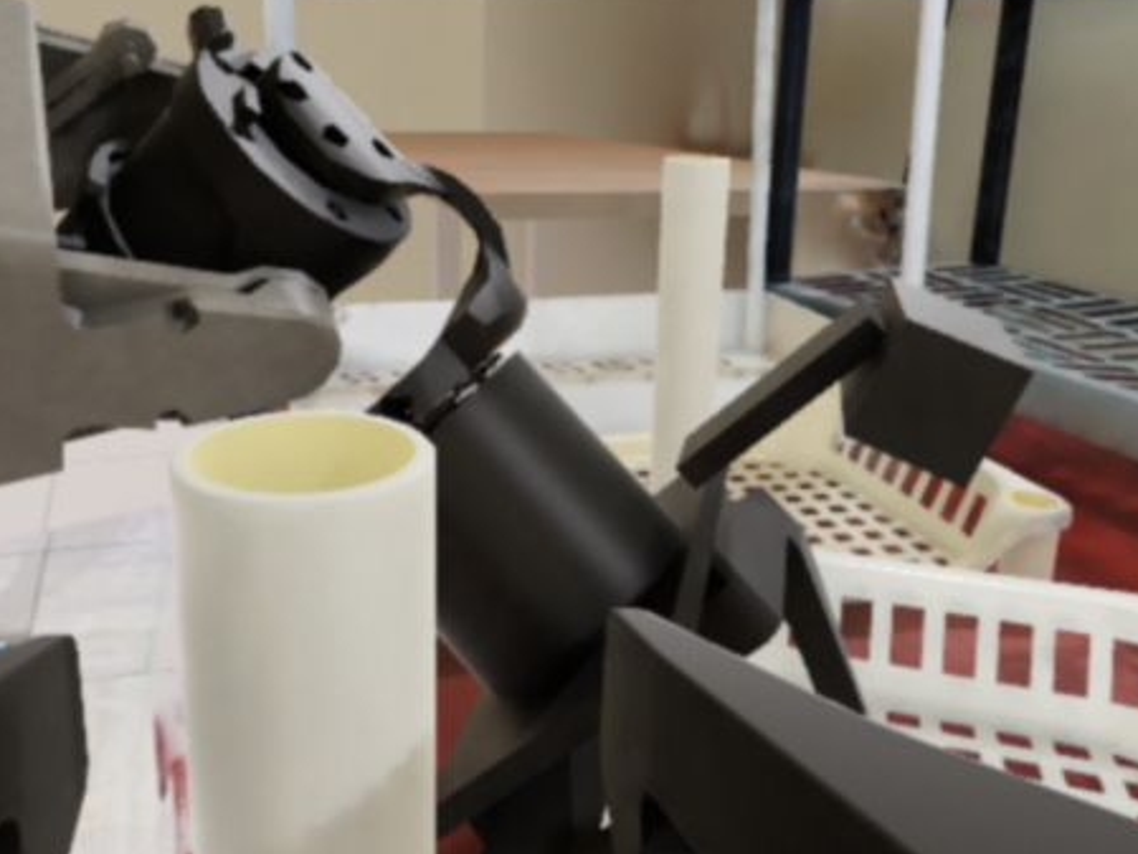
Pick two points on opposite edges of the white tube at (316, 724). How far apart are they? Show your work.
True size ≈ 1.9 cm
Endpoints: (185, 724), (435, 724)
Size in the image = 435 - 185 = 250 px
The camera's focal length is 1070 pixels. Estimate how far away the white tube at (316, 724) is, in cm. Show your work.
Depth = focal length · true size / size in the image = 1070 · 1.9 / 250 = 8.1 cm
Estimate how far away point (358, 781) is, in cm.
7.6
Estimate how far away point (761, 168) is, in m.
0.771
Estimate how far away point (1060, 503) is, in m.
0.428
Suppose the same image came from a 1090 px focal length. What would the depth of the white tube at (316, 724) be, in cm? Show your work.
Depth = focal length · true size / size in the image = 1090 · 1.9 / 250 = 8.3 cm
